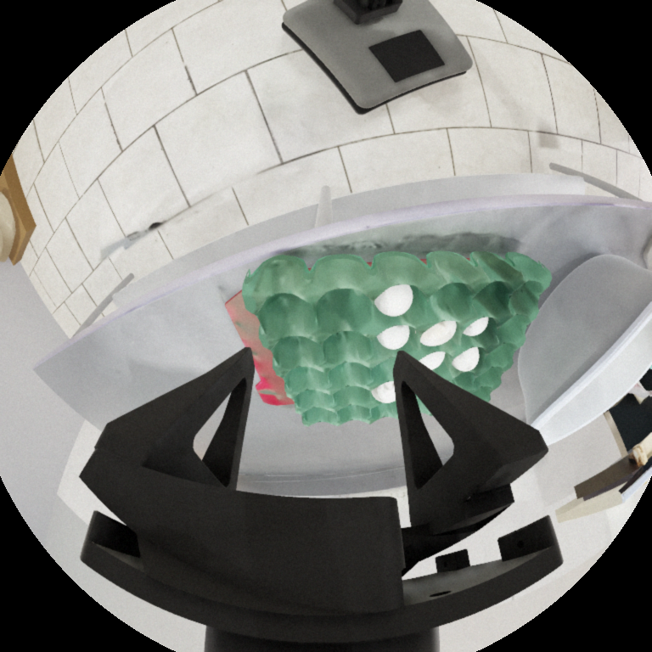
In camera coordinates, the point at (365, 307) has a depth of 244 mm.
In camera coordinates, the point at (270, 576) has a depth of 24 mm.
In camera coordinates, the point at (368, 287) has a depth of 206 mm.
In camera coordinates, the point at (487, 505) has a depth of 46 mm.
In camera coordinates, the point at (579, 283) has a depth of 201 mm.
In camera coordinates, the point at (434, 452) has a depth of 88 mm.
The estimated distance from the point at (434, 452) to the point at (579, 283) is 331 mm.
